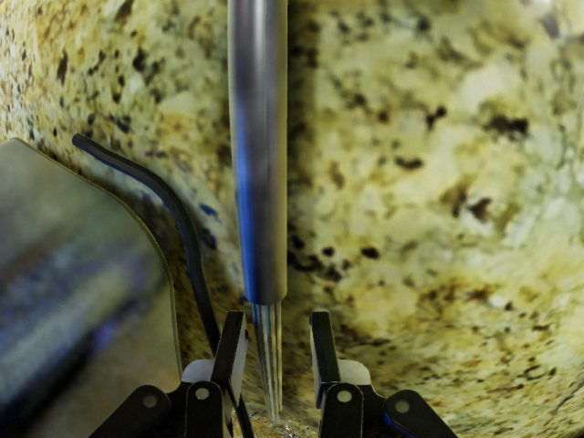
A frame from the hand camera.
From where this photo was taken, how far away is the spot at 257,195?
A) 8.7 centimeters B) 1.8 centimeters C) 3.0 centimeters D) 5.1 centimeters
A

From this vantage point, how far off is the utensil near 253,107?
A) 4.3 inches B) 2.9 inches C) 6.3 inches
B

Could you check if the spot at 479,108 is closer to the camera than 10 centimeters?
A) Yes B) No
A

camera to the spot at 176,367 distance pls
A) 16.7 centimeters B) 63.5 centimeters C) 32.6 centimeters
A

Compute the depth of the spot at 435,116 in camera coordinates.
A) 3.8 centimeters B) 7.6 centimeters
B

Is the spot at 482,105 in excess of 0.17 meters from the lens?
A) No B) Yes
A

